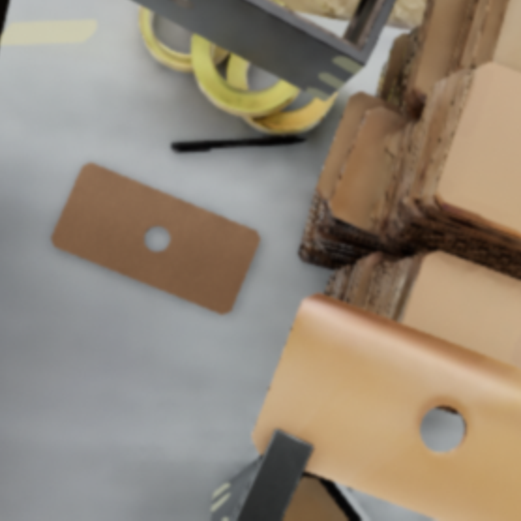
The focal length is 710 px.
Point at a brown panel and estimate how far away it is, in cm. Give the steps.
Position in the image: (90, 218)
Endpoints: (67, 202), (245, 275)
Size in the image = √((245 - 67)² + (275 - 202)²) = 192 px
Physical size ≈ 19.1 cm
Distance = focal length × physical size / size in the image = 710 × 19.1 / 192 = 70.6 cm
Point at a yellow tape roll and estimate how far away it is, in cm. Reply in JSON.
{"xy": [255, 98], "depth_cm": 68.4}
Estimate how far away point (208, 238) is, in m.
0.71
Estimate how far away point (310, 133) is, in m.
0.74
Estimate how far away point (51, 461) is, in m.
0.69
